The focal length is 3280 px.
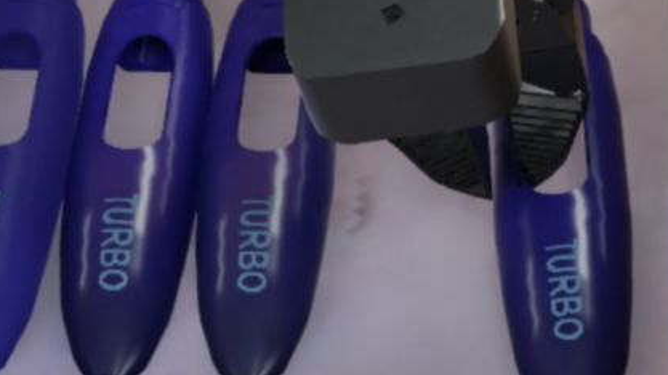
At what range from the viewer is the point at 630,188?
950 mm

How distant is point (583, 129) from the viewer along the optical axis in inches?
38.16

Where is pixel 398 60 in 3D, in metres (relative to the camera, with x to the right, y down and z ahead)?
(0.014, -0.027, 0.702)

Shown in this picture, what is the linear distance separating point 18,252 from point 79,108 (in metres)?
0.082

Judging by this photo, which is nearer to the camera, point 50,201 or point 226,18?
point 50,201

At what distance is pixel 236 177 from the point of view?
924mm

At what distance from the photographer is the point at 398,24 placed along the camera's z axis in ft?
2.318

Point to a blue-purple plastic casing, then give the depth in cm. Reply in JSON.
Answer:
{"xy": [556, 236], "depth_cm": 89.7}

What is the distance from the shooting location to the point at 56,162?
940mm

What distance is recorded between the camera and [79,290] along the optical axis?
2.980ft

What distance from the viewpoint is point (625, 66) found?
3.245ft

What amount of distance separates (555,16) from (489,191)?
2.98 inches

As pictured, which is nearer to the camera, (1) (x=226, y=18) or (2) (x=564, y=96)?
(2) (x=564, y=96)

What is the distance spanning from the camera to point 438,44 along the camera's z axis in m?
0.702

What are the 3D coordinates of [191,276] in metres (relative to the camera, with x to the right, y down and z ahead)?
(-0.040, 0.025, 0.931)

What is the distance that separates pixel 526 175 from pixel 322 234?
0.060 meters

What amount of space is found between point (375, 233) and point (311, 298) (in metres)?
0.039

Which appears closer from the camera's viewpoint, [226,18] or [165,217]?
[165,217]
